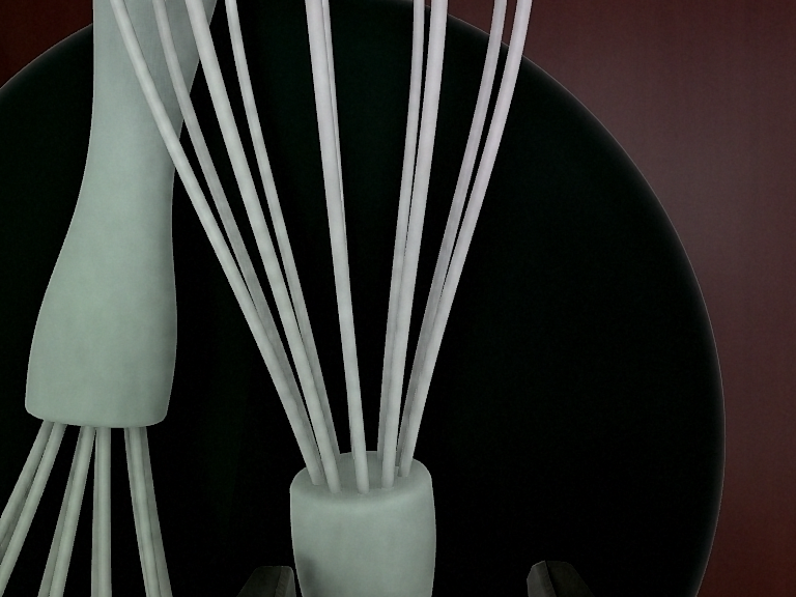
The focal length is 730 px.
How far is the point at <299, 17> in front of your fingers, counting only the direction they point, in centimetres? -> Approximately 6.3cm
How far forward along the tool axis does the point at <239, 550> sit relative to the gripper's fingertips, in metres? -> Approximately 0.024m
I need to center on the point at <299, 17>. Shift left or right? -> Left
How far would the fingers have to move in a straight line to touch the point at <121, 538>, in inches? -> Approximately 2.5in
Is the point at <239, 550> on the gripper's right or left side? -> Left
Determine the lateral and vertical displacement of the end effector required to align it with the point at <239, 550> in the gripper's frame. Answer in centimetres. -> Left by 3.0cm, then down by 1.9cm
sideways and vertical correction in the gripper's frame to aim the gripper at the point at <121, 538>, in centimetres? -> Left by 5.2cm, then down by 2.1cm
